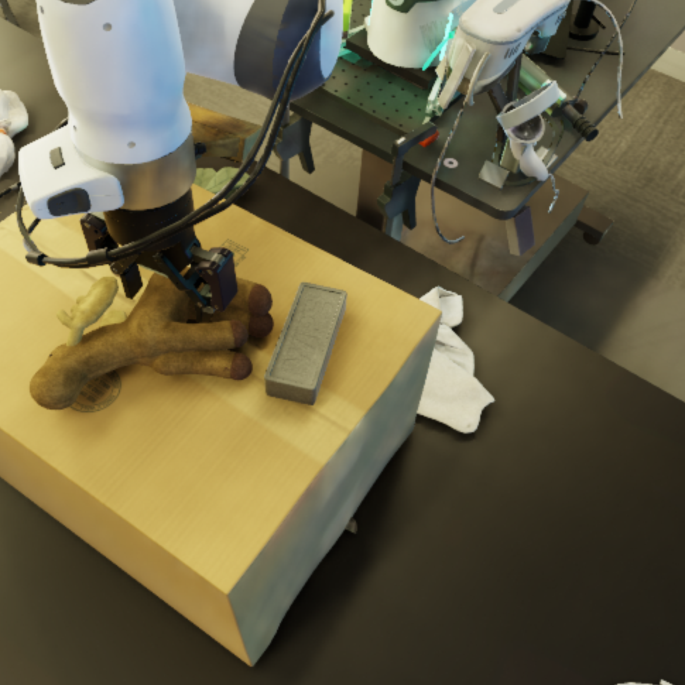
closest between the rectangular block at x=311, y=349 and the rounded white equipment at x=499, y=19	rectangular block
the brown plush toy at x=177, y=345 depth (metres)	0.661
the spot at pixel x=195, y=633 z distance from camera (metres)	0.807
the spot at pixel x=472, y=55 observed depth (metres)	0.965
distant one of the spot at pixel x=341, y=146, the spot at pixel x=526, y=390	spot at pixel x=341, y=146
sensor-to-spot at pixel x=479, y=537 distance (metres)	0.889
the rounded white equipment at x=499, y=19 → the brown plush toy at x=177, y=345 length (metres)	0.632
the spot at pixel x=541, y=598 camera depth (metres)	0.851
